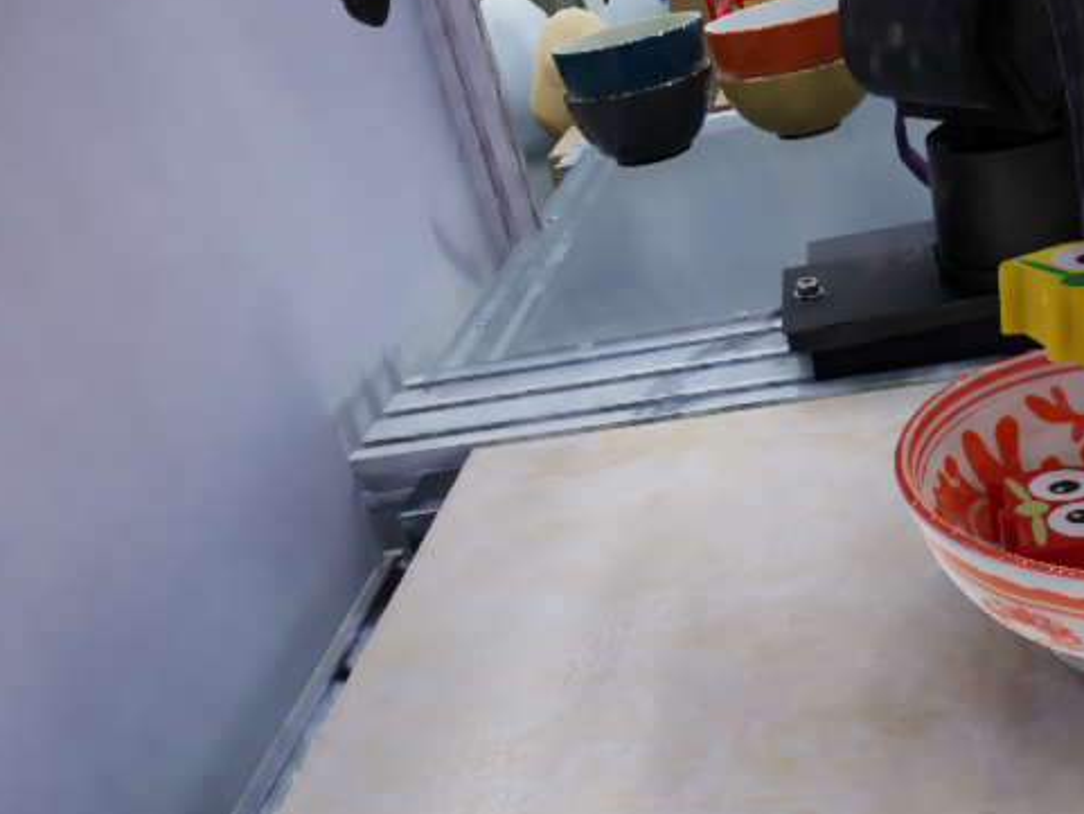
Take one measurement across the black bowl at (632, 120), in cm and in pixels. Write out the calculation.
Real size ≈ 10.2 cm
Opposite edges: (582, 135), (709, 103)
Size in pixels = √((709 - 582)² + (135 - 103)²) = 131 px
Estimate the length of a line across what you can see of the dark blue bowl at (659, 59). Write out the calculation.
Real size ≈ 11.3 cm
Opposite edges: (558, 75), (702, 39)
Size in pixels = √((702 - 558)² + (75 - 39)²) = 148 px
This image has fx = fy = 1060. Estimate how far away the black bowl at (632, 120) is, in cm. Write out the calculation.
Distance from the camera = focal length · real size / size in pixels = 1060 · 10.2 / 131 = 82.5 cm
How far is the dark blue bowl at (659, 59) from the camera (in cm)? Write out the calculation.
Distance from the camera = focal length · real size / size in pixels = 1060 · 11.3 / 148 = 80.9 cm
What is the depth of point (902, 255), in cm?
48.8
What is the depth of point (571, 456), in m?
0.46
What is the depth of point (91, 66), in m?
0.36
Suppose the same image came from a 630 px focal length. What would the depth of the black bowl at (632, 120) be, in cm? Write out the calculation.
Distance from the camera = focal length · real size / size in pixels = 630 · 10.2 / 131 = 49.1 cm
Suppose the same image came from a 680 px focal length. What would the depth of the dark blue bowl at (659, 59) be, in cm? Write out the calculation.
Distance from the camera = focal length · real size / size in pixels = 680 · 11.3 / 148 = 51.9 cm
